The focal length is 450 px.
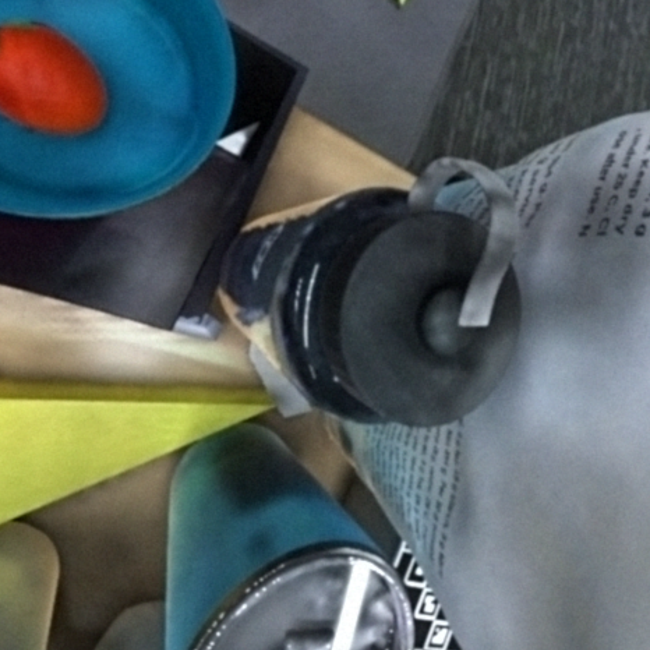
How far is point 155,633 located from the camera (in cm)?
30.5

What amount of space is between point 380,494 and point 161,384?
0.520 ft

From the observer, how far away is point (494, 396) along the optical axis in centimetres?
16.3

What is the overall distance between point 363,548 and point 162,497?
0.613ft

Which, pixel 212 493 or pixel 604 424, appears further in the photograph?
pixel 212 493

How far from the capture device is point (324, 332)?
14.3 cm

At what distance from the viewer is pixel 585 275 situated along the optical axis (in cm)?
13.7

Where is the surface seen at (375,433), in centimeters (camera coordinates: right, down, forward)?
(3.5, 5.1, 24.5)

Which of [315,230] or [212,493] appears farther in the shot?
[212,493]

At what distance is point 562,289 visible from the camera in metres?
0.146

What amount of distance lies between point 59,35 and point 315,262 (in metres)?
0.138

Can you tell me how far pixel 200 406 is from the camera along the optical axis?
0.296 metres

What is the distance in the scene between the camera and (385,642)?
0.688 feet

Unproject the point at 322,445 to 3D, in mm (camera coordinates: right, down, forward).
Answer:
(12, 82, 366)

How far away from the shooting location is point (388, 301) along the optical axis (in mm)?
131

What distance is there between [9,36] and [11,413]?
0.576 ft
